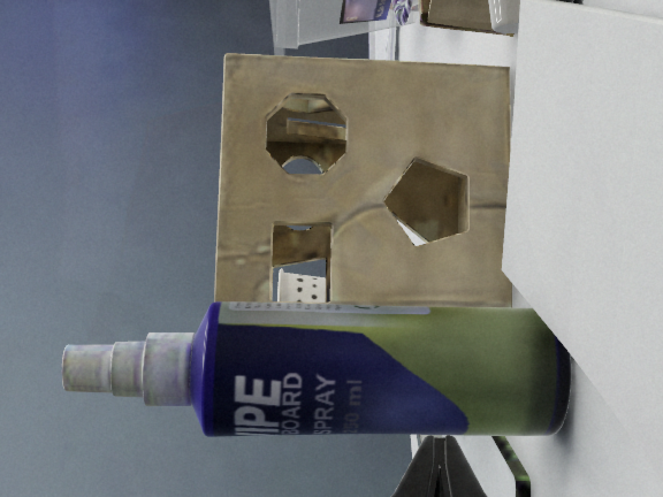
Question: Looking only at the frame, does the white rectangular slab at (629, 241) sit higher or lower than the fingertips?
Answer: higher

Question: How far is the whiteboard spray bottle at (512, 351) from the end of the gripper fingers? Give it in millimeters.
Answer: 187 millimeters

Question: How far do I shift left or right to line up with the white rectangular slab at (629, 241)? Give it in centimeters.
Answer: right 5.5 centimeters

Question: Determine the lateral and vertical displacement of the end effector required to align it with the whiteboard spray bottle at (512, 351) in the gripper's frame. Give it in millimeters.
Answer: right 27 millimeters, then down 28 millimeters

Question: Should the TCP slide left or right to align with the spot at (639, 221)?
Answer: right

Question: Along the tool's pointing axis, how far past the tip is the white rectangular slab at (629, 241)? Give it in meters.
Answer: 0.104 meters

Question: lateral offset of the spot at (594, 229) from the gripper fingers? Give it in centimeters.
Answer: right 4.9 centimeters

